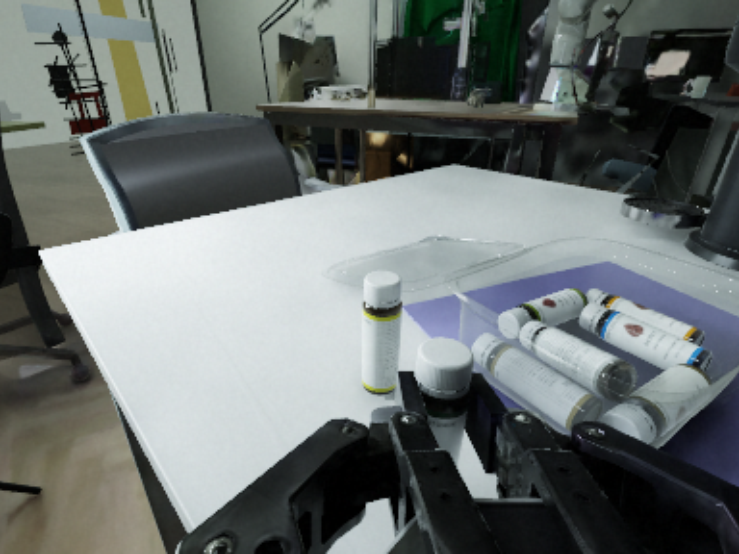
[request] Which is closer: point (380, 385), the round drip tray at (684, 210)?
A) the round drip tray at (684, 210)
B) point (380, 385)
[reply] B)
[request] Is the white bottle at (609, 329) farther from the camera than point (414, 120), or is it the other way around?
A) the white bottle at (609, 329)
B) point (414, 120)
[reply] B)
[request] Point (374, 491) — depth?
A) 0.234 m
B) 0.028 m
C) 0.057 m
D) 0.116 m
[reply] D)
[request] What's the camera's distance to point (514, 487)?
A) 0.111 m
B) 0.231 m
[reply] A)
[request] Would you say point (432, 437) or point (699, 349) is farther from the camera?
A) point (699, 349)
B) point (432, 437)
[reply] A)
